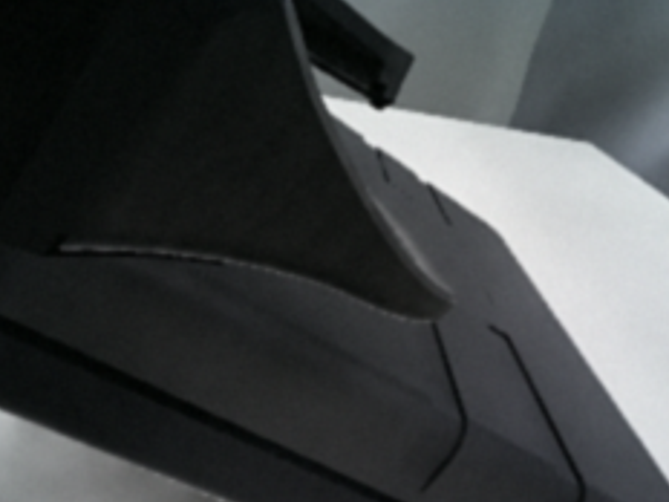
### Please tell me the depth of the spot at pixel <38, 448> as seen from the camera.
approx. 22.5 cm

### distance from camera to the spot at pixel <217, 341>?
approx. 11.7 cm

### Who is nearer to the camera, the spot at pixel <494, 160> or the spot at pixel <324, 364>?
the spot at pixel <324, 364>

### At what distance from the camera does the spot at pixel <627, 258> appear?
approx. 54.1 cm

